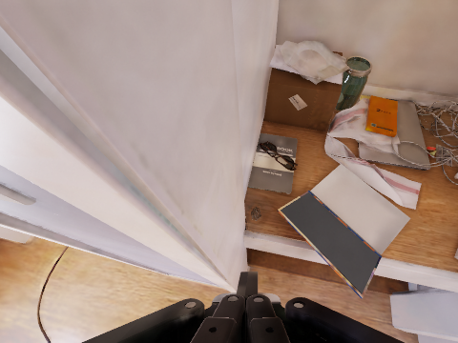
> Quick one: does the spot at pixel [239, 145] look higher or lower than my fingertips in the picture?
higher
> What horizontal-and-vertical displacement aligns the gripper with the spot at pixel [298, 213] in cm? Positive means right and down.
[+10.4, -1.1]
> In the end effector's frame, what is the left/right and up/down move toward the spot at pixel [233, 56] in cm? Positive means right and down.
[-1.5, -18.1]
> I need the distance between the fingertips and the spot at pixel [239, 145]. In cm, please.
18.7
